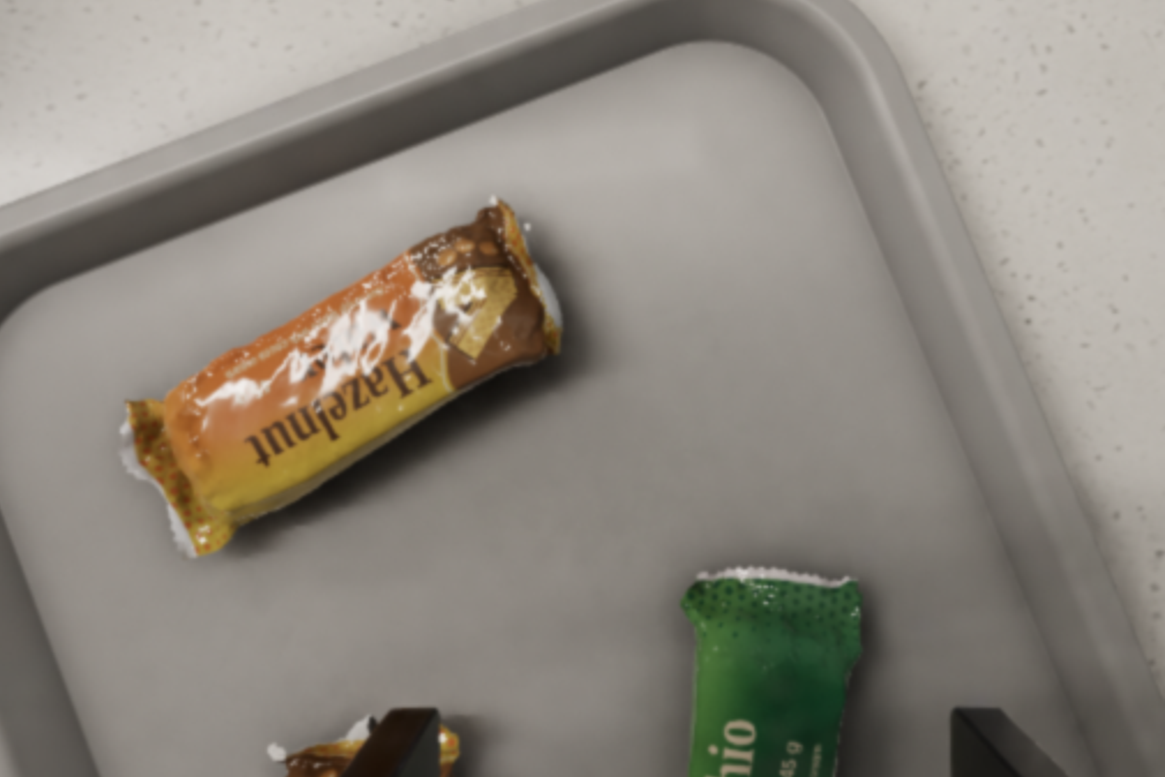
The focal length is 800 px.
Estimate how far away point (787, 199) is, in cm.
24.0
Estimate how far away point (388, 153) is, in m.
0.237
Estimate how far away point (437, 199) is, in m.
0.238
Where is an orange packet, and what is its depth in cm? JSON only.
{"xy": [291, 418], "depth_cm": 20.8}
